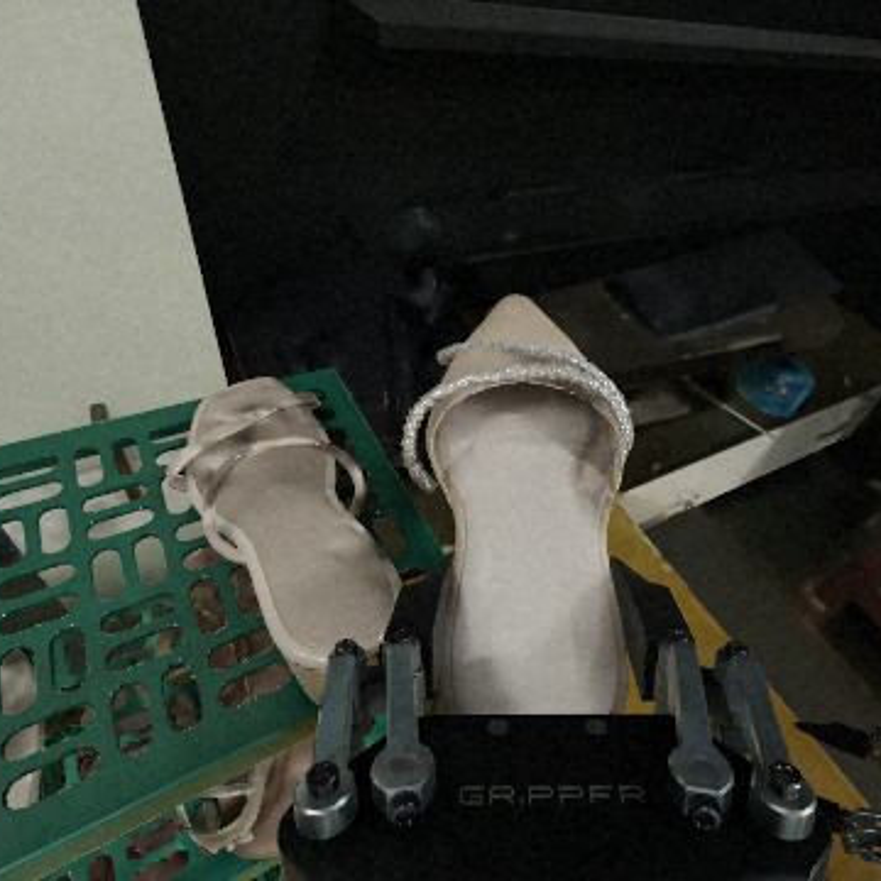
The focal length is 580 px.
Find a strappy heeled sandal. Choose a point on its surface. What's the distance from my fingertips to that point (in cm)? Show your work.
Where the fingertips would meet: at (531, 559), depth ≈ 21.2 cm
Strappy heeled sandal: at (253, 500), depth ≈ 32.6 cm
Forward = object depth - fingertip depth = 32.6 - 21.2 = 11.4 cm
Right of the fingertips ≈ -15.3 cm
Down from the fingertips ≈ -1.0 cm
Total distance = √(forward² + right² + down²) = √(11.4² + (-15.3)² + (-1.0)²) = 19.1 cm
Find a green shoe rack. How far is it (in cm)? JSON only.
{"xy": [47, 825], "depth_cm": 23.2}
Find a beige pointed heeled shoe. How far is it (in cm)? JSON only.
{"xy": [534, 493], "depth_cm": 24.3}
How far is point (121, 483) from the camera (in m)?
0.349
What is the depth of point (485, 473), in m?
0.263
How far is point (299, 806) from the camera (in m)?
0.093
